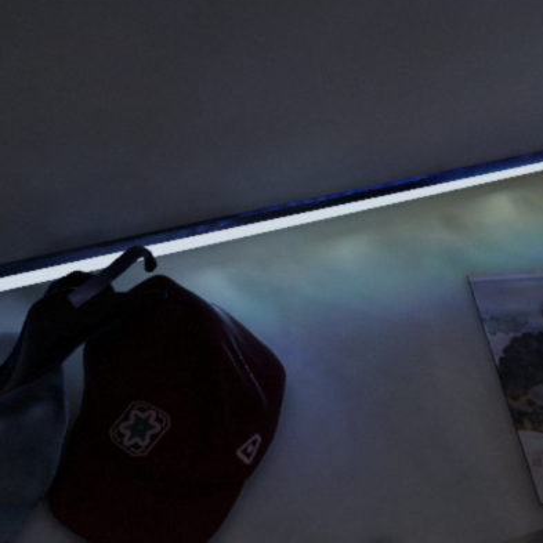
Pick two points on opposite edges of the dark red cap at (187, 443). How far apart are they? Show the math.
Actual size: about 17.3 cm
Endpoints: (84, 383), (247, 478)
Size in the image = sqrt((247 - 84)^2 + (478 - 383)^2) = 189 px
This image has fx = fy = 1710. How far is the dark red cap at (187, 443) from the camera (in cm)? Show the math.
Distance from the camera = focal length * actual size / size in the image = 1710 * 17.3 / 189 = 156.5 cm
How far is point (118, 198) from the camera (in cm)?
166.2
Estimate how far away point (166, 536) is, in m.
1.523
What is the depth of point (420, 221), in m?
1.839
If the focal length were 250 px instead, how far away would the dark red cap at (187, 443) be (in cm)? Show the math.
Distance from the camera = focal length * actual size / size in the image = 250 * 17.3 / 189 = 22.9 cm
